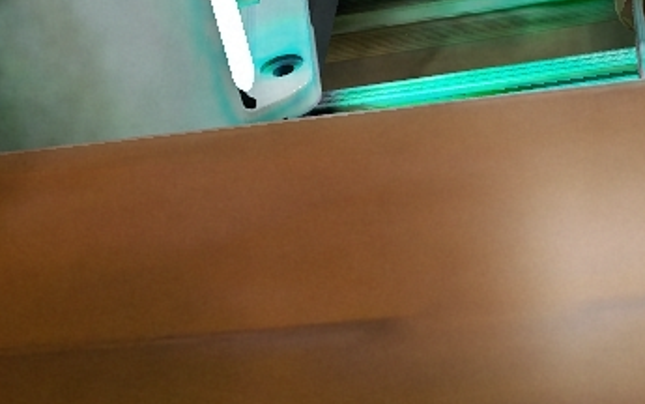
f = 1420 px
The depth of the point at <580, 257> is 304 mm.
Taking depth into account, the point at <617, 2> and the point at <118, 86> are 215 mm apart.
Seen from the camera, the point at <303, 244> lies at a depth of 333 mm.
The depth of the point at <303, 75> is 527 mm.
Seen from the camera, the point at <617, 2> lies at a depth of 577 mm.
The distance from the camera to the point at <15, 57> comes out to 468 mm.
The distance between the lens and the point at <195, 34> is 493 mm.
